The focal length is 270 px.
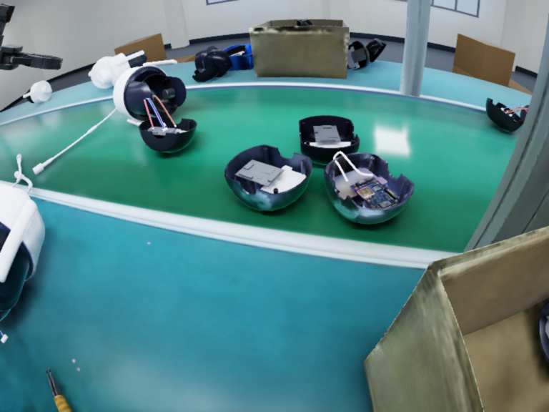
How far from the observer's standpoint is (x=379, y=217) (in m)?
0.287

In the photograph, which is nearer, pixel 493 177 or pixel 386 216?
pixel 386 216

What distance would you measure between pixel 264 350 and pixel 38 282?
33.1cm

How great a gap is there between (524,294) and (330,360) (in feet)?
0.589

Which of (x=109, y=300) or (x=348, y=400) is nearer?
(x=348, y=400)

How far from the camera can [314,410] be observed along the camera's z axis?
0.176 meters

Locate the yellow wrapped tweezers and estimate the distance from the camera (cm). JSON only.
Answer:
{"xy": [63, 406], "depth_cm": 15.4}

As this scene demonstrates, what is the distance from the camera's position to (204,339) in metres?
0.228

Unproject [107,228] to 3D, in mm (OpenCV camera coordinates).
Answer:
(-241, 33, 345)

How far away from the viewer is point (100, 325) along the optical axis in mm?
236

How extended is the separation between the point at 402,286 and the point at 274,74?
0.700 metres

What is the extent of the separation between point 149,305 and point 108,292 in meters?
0.062

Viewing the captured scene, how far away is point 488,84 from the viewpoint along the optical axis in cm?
74.9

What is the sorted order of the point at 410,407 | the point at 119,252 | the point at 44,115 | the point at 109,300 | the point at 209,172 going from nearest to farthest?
the point at 410,407, the point at 109,300, the point at 119,252, the point at 209,172, the point at 44,115

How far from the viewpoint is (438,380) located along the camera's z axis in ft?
0.261

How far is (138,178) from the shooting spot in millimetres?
438

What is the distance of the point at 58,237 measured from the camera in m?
0.338

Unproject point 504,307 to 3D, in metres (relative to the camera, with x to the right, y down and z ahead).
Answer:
(0.195, 0.087, 0.163)
